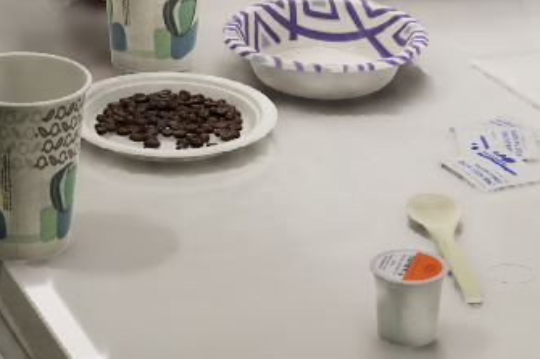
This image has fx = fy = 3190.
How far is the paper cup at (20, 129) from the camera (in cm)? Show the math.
True size ≈ 13.6 cm
Edge pixels: (20, 53), (20, 262)
Size in the image = 262 − 53 = 209 px
Distance from the camera = focal length × true size / size in the image = 3190 × 13.6 / 209 = 207.6 cm
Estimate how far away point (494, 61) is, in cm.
240.4
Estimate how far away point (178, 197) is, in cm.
215.0
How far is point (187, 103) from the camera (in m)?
2.27
